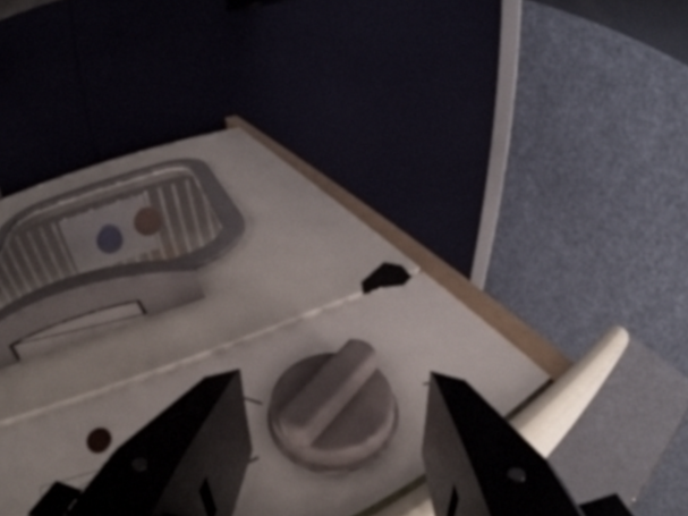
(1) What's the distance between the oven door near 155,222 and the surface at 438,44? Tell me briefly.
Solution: Just about 59.4 cm.
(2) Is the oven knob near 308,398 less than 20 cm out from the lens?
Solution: Yep
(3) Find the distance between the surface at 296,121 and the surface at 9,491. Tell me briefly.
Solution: About 55.7 cm apart.
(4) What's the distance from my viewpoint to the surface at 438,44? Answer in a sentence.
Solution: It's 60.0 cm away.
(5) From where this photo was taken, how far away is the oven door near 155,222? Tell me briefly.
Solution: Estimated at 23.6 cm.
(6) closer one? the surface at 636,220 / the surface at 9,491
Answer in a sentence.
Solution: The surface at 9,491 is closest.
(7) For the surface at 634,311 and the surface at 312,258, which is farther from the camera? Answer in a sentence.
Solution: The farther one is the surface at 634,311.
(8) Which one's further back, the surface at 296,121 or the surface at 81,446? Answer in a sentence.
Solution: The more distant is the surface at 296,121.
